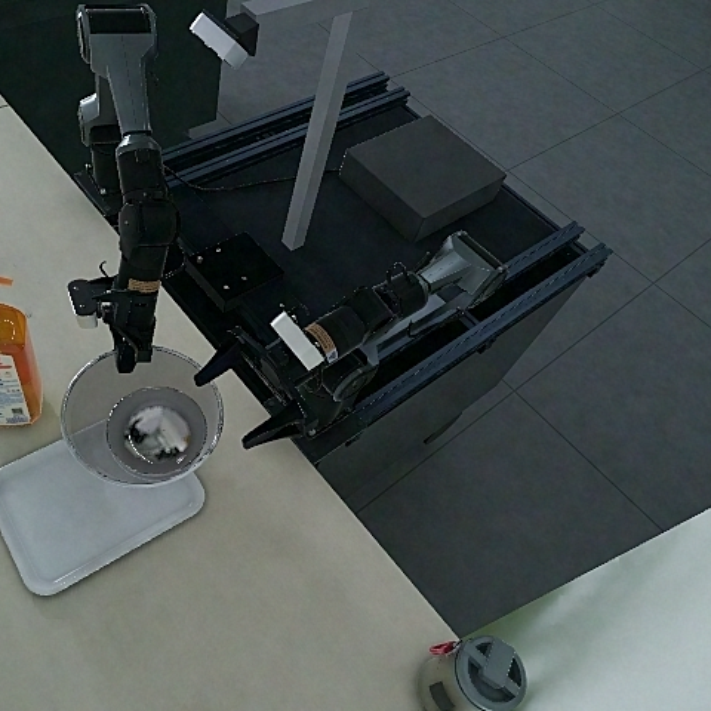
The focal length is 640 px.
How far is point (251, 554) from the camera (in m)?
0.88
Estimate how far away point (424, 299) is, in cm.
85.2
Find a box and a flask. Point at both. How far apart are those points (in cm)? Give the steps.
Box: pixel (433, 171), depth ≈ 130.7 cm
Flask: pixel (464, 683), depth ≈ 69.6 cm
Offset across the image ≈ 74.7 cm
Depth offset = 130.7 - 69.6 = 61.1 cm
Straight-line distance = sqrt(offset across the image^2 + depth offset^2) = sqrt(74.7^2 + 61.1^2) = 96.5 cm
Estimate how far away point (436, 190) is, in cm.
127.4
